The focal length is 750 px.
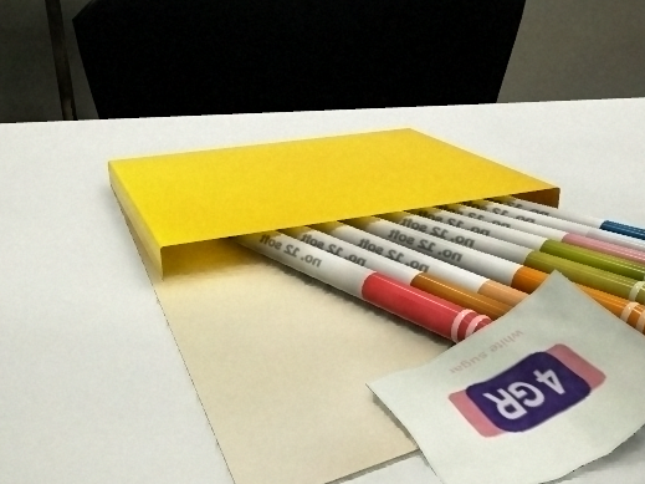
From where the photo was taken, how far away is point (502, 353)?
0.140 m

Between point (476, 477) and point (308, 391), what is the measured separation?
0.036 m

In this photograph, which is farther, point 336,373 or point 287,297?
point 287,297

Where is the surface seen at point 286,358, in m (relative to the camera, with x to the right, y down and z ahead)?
(-0.007, 0.024, 0.150)

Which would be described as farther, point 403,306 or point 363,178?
point 363,178

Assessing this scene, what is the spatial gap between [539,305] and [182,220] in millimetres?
100

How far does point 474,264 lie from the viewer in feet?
0.585

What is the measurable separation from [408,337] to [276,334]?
0.028 meters

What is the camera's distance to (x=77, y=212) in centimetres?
24.3

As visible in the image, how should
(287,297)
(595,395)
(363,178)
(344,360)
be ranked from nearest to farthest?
(595,395), (344,360), (287,297), (363,178)

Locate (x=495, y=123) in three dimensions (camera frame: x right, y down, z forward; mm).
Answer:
(81, -55, 352)

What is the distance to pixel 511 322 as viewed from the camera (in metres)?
0.144

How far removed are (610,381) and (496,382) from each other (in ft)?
0.063

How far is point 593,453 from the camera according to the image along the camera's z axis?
0.118 meters

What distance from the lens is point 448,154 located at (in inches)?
10.30

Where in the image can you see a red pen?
[383,293]

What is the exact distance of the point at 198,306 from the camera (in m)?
0.173

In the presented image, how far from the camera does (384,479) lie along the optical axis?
0.383ft

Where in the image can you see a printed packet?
[513,404]
